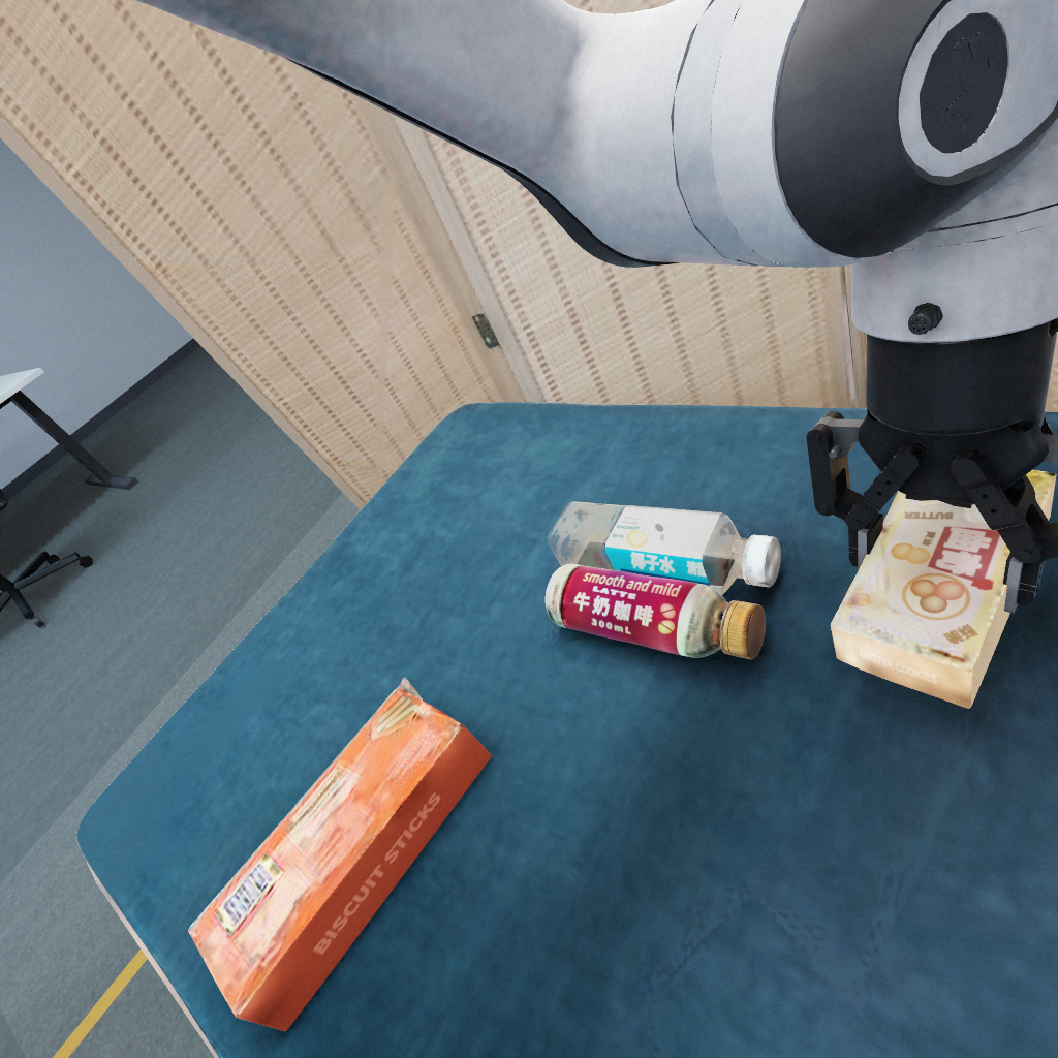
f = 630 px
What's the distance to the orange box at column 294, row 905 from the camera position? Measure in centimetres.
42.9 centimetres
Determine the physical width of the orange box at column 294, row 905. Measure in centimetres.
9.8 centimetres
